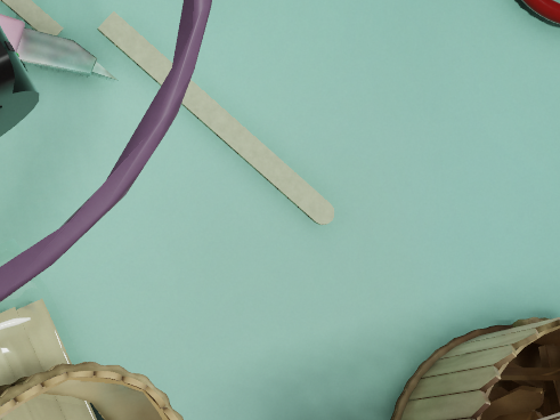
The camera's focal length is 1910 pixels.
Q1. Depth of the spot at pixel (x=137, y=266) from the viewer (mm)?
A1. Approx. 735 millimeters

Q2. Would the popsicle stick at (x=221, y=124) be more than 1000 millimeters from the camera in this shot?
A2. No

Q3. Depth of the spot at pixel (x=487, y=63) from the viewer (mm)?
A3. Approx. 784 millimeters

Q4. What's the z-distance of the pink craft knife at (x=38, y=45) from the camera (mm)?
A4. Approx. 731 millimeters

